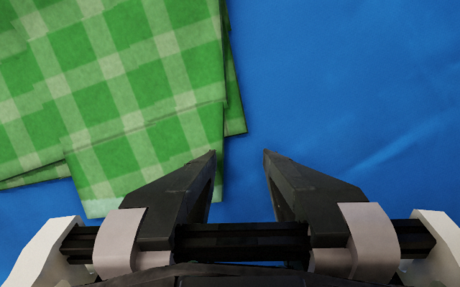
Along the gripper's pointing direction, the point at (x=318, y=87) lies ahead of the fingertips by 1 in.
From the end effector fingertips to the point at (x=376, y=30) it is 5 in.
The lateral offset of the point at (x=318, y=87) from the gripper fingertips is 2 in to the right.
